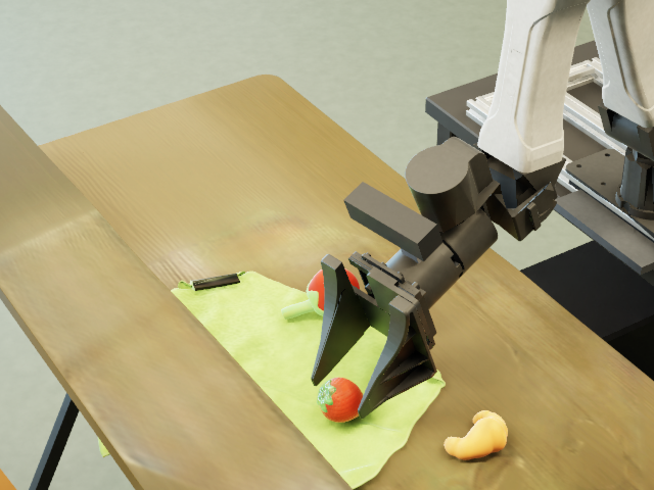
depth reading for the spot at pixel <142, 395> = 1.31 m
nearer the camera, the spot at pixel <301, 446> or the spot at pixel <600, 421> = the spot at pixel <301, 446>
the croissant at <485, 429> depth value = 1.42 m
